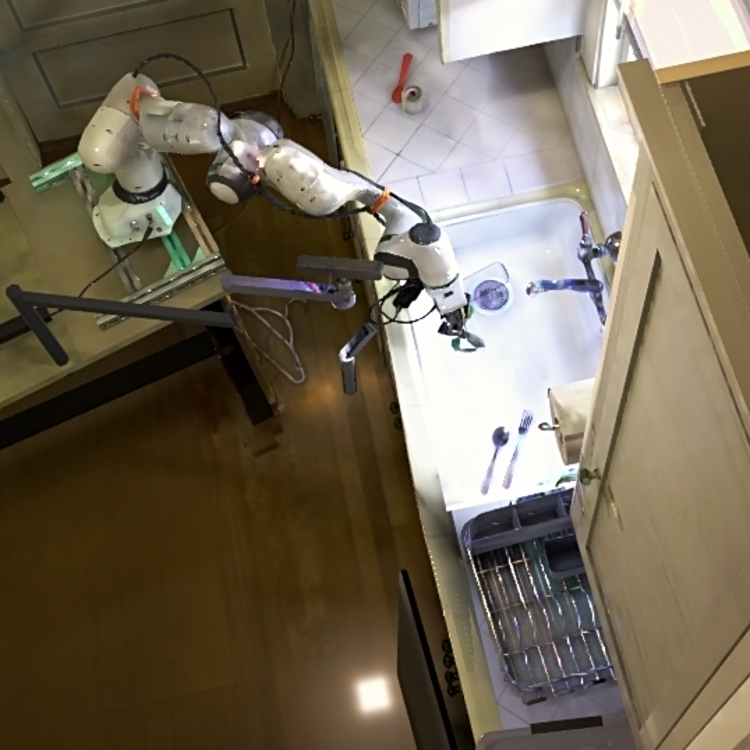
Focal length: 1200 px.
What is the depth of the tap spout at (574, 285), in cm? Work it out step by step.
Real span ≈ 17.8 cm
Edges: (525, 289), (603, 283)
Apparent span = √((603 − 525)² + (289 − 283)²) = 78 px
Distance from the camera = focal length × real span ÷ apparent span = 1200 × 17.8 ÷ 78 = 273.8 cm
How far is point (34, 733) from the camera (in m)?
3.34
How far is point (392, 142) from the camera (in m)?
3.01
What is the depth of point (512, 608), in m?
2.44
